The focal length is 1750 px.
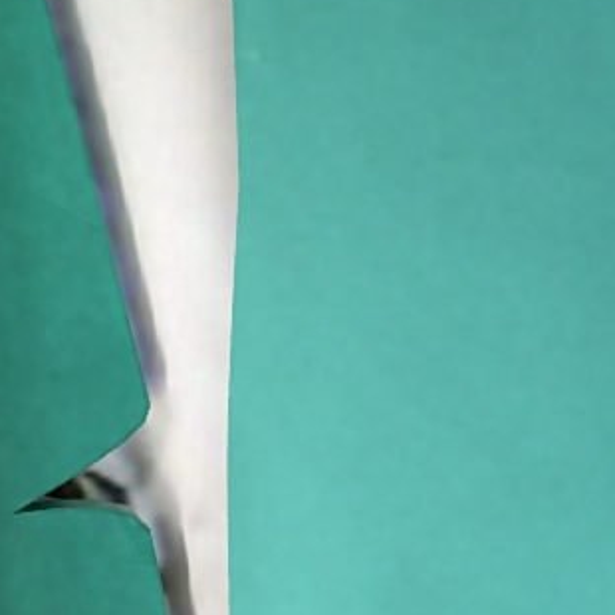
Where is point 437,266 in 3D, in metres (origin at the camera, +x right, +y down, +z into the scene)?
(0.013, -0.004, 0.171)

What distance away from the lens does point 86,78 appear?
181 millimetres

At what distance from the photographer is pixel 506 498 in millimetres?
186

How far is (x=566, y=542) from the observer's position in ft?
0.618

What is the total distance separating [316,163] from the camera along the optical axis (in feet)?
0.544

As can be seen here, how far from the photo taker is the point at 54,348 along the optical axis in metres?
0.190

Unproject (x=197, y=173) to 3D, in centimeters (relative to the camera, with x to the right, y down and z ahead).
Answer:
(-1.2, -1.4, 18.6)

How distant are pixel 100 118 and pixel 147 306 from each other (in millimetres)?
23

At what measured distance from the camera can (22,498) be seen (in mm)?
195

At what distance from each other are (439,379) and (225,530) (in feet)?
0.149

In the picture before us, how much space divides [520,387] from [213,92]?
0.044 meters

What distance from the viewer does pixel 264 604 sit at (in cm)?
19.7

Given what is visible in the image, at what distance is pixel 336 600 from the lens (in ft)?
0.642

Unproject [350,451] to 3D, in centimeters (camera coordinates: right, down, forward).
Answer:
(0.4, 1.5, 18.4)

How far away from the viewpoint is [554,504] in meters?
0.186
